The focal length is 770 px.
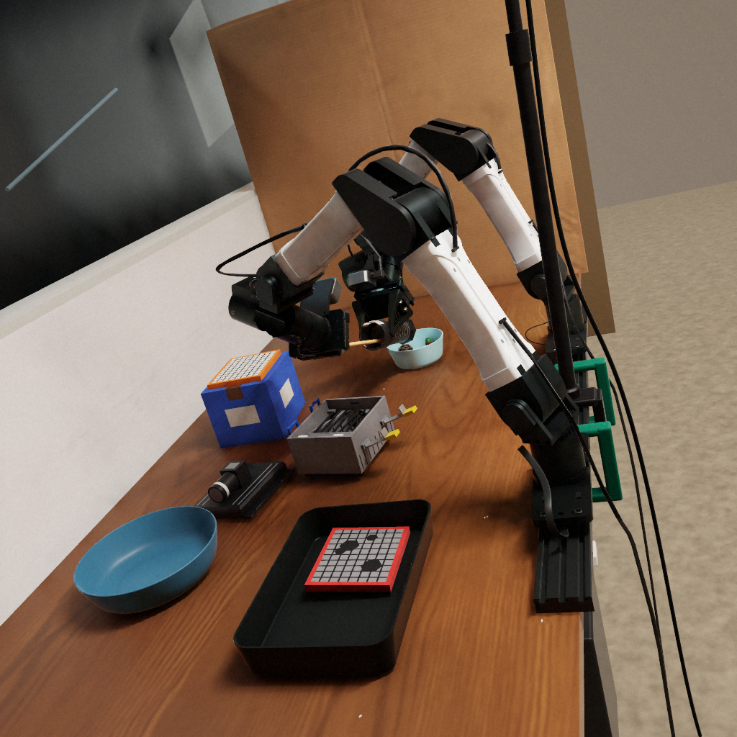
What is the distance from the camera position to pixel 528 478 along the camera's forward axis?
1.063 meters

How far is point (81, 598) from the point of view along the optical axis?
107.8 cm

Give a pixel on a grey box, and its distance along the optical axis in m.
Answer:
(328, 449), 1.180 m

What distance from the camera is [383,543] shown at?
0.977 metres

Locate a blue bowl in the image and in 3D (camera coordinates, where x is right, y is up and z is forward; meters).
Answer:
(108, 573), at (-0.373, -0.293, 1.099)

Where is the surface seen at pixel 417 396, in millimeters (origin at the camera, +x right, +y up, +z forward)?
(91, -53, 1420)

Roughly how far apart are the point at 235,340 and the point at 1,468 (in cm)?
77.4

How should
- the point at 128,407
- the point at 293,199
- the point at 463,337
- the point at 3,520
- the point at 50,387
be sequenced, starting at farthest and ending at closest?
the point at 293,199 → the point at 128,407 → the point at 50,387 → the point at 3,520 → the point at 463,337

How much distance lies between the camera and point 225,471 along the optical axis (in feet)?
3.959

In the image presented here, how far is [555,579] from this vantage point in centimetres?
82.8

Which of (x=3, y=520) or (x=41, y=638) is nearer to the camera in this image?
(x=41, y=638)

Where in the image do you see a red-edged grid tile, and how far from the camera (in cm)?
(348, 565), 94.5 cm

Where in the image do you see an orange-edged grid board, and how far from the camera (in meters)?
(227, 376), 1.416 meters

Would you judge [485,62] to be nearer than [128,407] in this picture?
No

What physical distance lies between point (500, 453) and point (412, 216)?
0.422 metres

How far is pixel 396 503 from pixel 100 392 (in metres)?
0.614

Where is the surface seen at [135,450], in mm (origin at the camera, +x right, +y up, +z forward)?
(-426, -150, 1404)

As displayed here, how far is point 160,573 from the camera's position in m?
1.078

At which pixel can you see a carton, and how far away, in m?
(246, 425), 1.404 m

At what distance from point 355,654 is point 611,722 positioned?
0.851m

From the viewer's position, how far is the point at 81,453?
1.268 m

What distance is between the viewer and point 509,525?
973 mm
